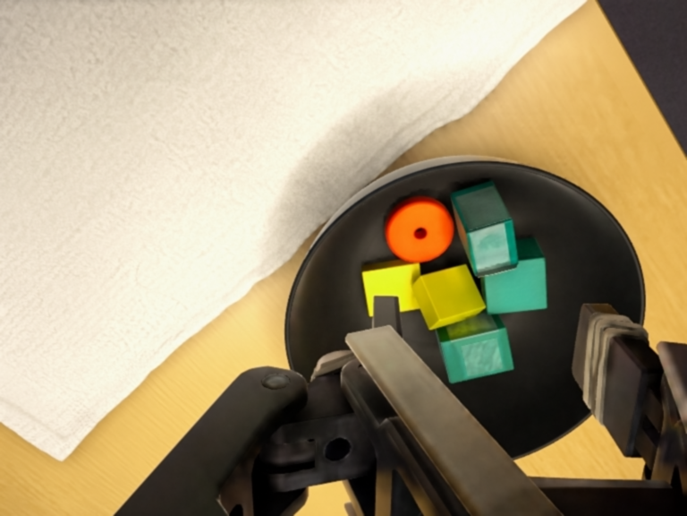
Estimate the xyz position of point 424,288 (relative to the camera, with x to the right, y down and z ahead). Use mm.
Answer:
(43, 16, 325)

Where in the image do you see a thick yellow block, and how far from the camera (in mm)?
(453, 288), 328 mm

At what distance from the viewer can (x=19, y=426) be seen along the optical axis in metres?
0.39

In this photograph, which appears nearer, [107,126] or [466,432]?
[466,432]

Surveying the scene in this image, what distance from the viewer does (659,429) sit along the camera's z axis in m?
0.12

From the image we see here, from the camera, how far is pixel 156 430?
15.68 inches

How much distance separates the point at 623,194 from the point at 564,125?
54 mm

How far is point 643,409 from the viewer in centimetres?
13.0

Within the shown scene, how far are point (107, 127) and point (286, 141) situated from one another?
0.09 m

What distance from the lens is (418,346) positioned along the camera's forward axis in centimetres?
37.1

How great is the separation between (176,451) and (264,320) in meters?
0.27

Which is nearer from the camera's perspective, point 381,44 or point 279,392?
point 279,392

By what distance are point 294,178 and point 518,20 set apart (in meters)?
0.13

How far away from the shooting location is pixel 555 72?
12.09 inches

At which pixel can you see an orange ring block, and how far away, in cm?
(402, 215), 32.1 cm

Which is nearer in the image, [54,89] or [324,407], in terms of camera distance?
[324,407]

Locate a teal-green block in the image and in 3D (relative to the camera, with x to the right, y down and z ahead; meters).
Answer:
(478, 231), at (0.064, -0.013, 0.294)

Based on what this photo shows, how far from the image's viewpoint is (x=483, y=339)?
0.32 metres

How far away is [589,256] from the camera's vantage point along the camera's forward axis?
320mm

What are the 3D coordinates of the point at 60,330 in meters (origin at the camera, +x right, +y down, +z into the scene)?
(-0.166, 0.042, 0.361)
